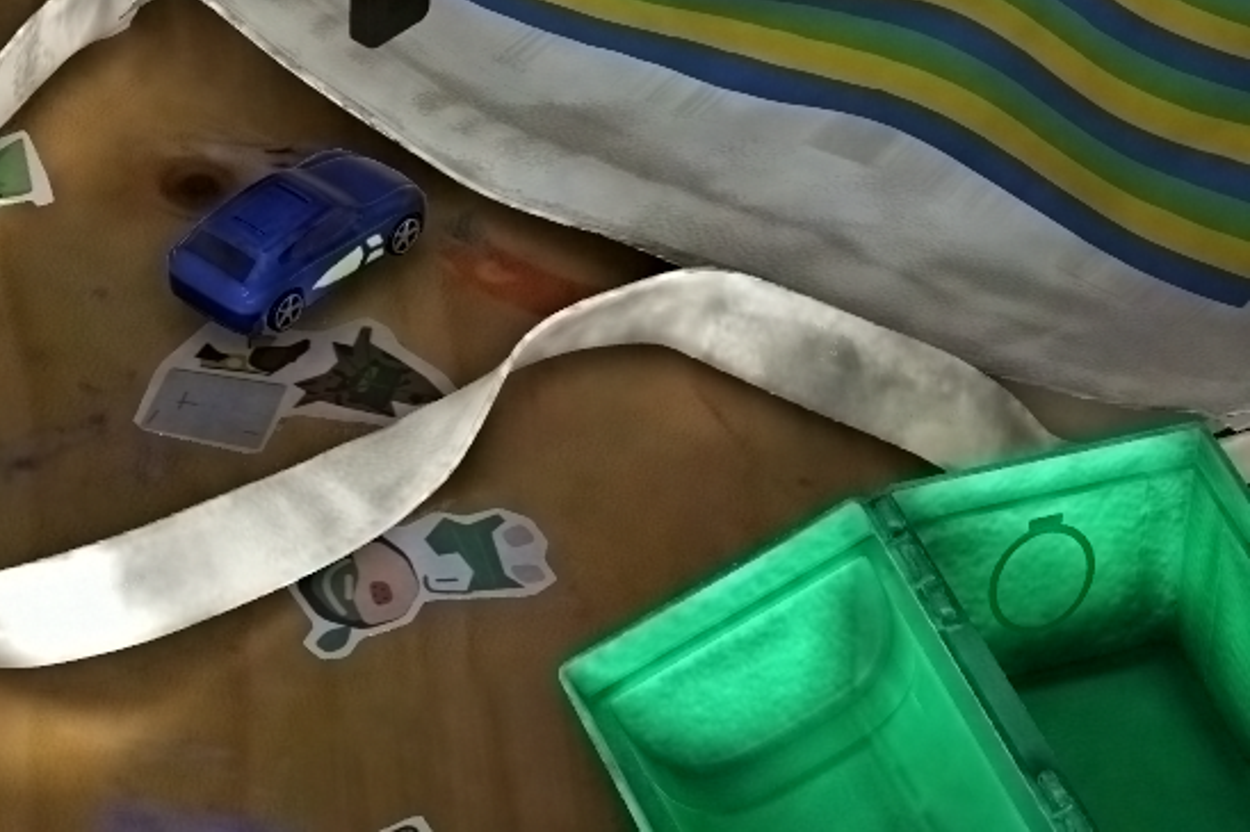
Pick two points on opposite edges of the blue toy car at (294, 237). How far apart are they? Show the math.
Real size ≈ 3.2 cm
Edge pixels: (257, 180), (329, 291)
Size in the image = √((329 − 257)² + (291 − 180)²) = 132 px
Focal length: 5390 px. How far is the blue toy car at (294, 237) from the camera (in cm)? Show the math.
Distance from the camera = focal length × real size ÷ size in the image = 5390 × 3.2 ÷ 132 = 130.7 cm
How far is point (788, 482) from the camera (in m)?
1.251
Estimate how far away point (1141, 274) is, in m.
1.310
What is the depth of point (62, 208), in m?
1.336
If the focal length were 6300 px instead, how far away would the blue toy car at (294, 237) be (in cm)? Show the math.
Distance from the camera = focal length × real size ÷ size in the image = 6300 × 3.2 ÷ 132 = 152.7 cm
